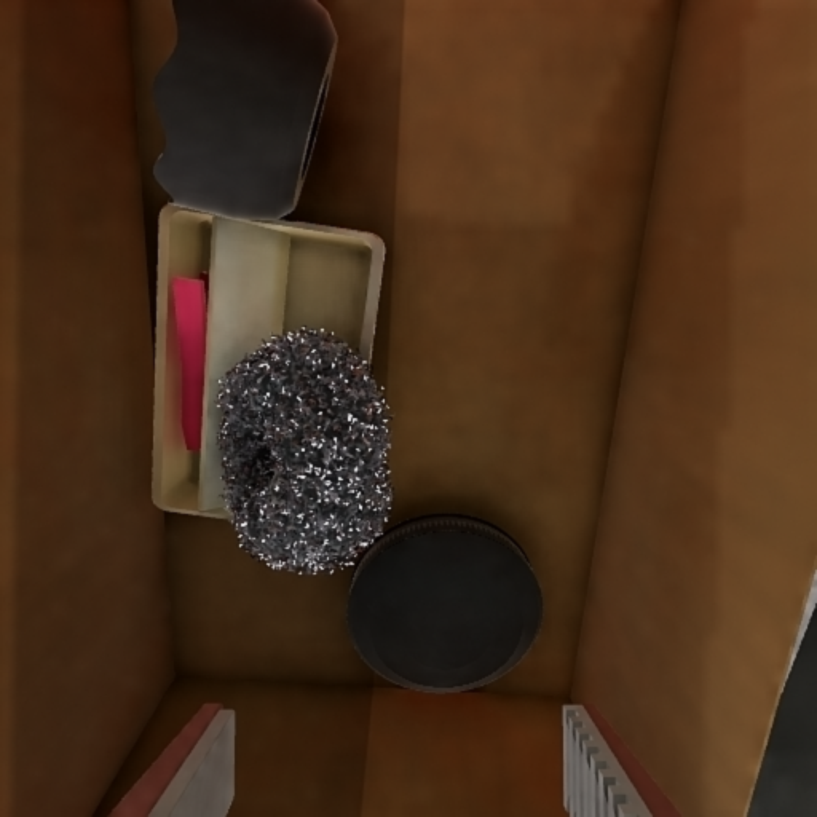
Aligning the claw with the black round case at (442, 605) in the gripper's own frame takes 0.6 inches to the right and 0.1 inches up.
Aligning the TCP with the steel wool scourer requires a shift to the left.
The in-plane displacement between the gripper axis and the dark scalloped holder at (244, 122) amounts to 1.5 inches to the left and 5.5 inches up.
The lateral and vertical move bringing the gripper in line with the surface at (286, 294) is 1.7 inches to the left and 4.6 inches up.
